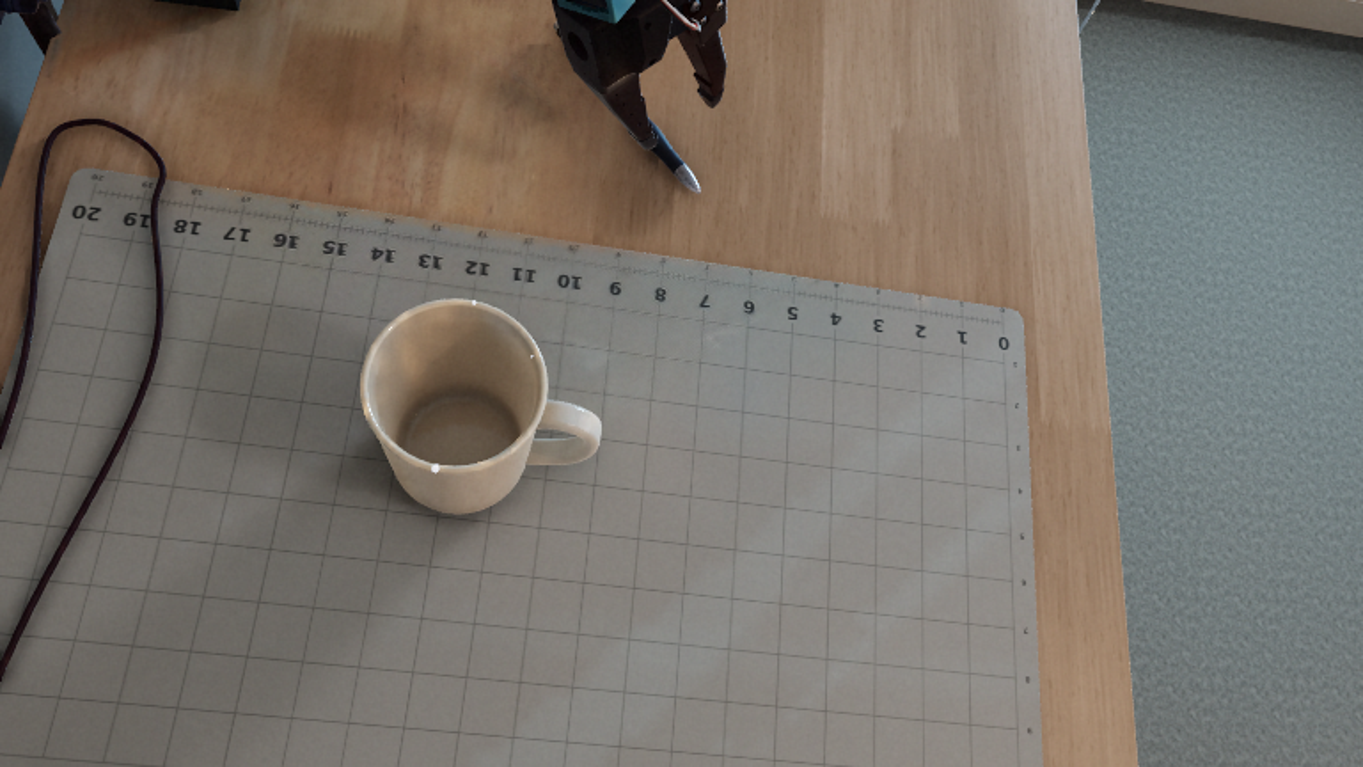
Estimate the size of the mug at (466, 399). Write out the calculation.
Physical size ≈ 7.7 cm
Opposite edges: (381, 444), (543, 360)
Apparent size = √((543 - 381)² + (444 - 360)²) = 182 px
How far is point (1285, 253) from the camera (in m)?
1.823
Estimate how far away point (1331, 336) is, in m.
1.777
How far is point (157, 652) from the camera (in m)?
0.503
